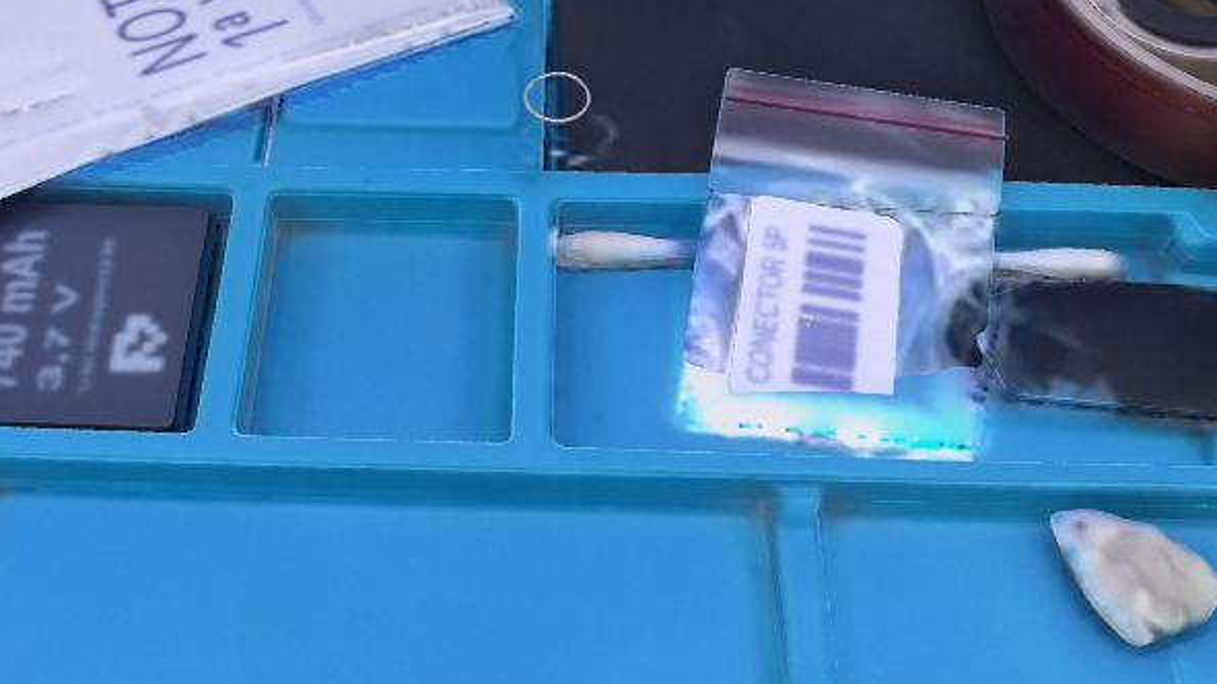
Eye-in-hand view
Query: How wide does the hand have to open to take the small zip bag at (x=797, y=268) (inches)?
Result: 1.7 in
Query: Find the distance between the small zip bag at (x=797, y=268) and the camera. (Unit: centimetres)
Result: 21.4 cm
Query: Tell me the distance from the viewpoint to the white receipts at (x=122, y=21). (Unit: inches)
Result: 9.4 in
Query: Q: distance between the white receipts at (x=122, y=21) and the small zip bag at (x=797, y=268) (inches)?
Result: 4.5 in
